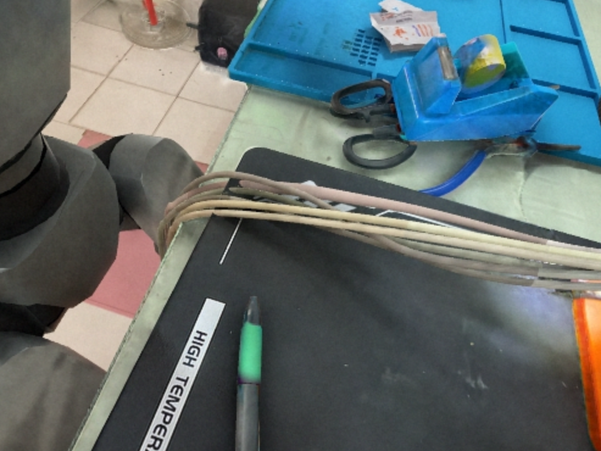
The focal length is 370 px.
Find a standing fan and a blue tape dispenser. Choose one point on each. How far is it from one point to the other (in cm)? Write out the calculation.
Standing fan: at (160, 16), depth ≈ 155.0 cm
Blue tape dispenser: at (437, 99), depth ≈ 21.9 cm
Offset across the image ≈ 113.6 cm
Depth offset = 155.0 − 21.9 = 133.1 cm
Distance = √(offset across the image² + depth offset²) = √(113.6² + 133.1²) = 175.0 cm
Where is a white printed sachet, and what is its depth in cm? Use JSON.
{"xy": [413, 33], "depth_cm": 31.6}
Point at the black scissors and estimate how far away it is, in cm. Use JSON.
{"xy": [354, 113], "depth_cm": 26.5}
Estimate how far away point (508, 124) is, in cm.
23.7
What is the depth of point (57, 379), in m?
0.267
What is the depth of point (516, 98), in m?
0.221
